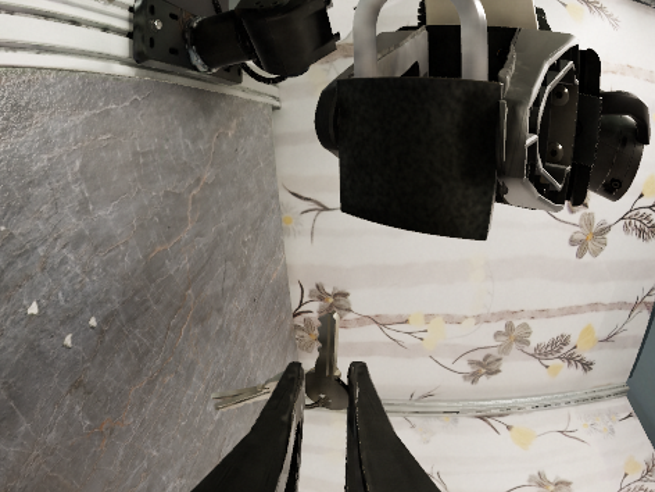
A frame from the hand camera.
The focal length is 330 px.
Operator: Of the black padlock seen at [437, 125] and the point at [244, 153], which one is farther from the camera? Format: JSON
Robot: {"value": "point at [244, 153]"}
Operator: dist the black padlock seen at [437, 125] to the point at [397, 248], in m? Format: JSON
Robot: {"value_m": 0.639}
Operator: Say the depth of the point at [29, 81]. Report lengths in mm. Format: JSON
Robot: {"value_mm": 145}
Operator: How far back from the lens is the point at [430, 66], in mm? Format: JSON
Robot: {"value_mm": 112}
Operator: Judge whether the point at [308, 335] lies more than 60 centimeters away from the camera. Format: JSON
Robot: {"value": true}
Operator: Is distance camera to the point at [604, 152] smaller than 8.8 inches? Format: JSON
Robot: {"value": true}
